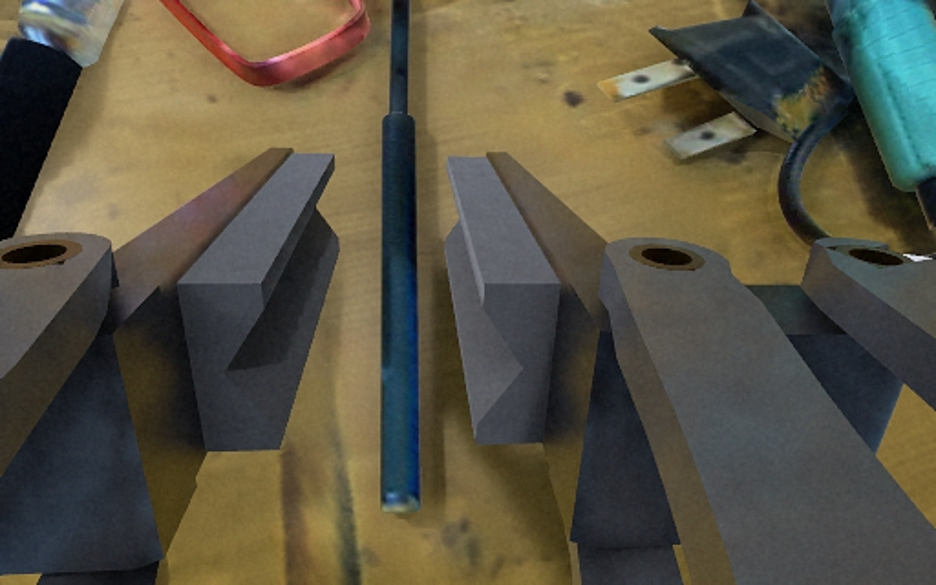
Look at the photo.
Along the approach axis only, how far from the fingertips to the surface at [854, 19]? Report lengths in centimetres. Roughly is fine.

The surface at [854, 19] is 4 cm ahead.

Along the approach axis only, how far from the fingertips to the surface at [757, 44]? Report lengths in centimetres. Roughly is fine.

The surface at [757, 44] is 4 cm ahead.

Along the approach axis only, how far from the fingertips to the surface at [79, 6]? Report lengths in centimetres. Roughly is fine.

The surface at [79, 6] is 5 cm ahead.

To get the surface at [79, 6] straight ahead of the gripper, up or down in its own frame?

It's up.

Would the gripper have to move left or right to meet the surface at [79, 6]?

It's left for the surface at [79, 6].

